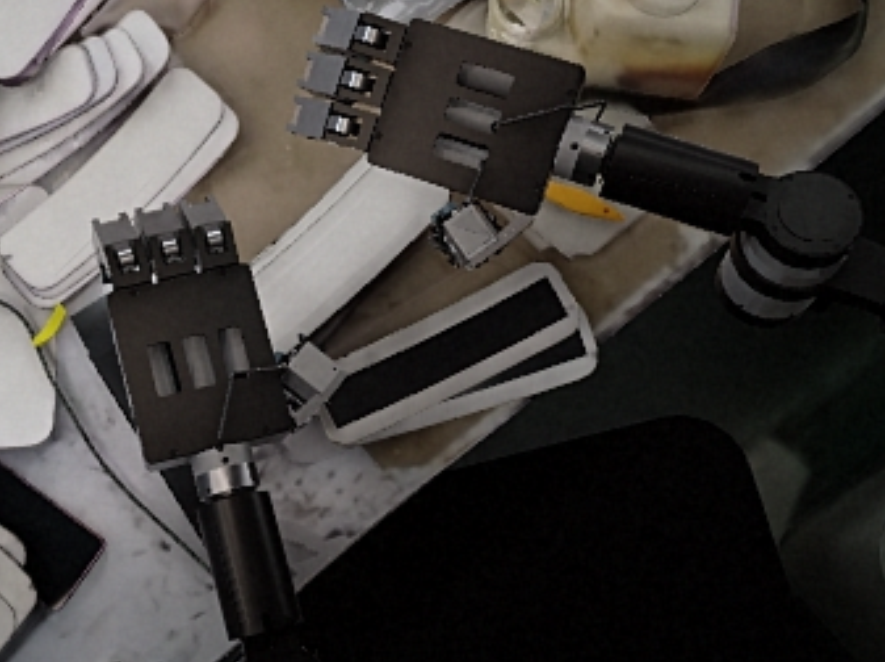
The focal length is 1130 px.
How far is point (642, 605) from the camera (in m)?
1.269
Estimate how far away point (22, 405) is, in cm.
102.1
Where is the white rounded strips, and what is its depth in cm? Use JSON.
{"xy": [66, 242], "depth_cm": 104.8}
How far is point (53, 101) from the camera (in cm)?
107.0
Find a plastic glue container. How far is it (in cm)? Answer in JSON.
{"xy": [610, 53], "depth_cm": 96.4}
